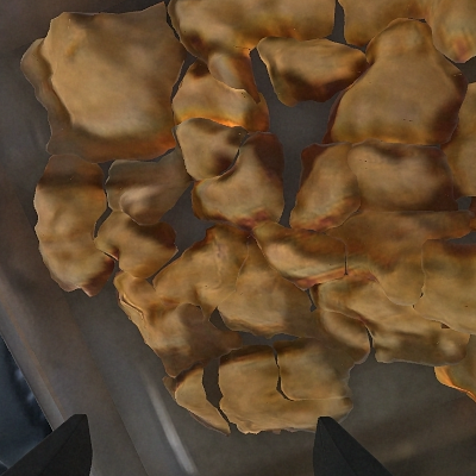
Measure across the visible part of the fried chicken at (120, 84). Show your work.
True size ≈ 5.2 cm
Edge pixels: (34, 93), (178, 78)
Apparent size = √((178 − 34)² + (93 − 78)²) = 145 px
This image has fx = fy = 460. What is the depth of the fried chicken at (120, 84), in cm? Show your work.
Distance from the camera = focal length × true size / apparent size = 460 × 5.2 / 145 = 16.5 cm
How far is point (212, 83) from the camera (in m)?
0.163
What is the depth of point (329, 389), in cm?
19.7
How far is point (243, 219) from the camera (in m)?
0.173
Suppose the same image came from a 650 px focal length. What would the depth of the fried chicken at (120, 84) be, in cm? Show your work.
Distance from the camera = focal length × true size / apparent size = 650 × 5.2 / 145 = 23.3 cm
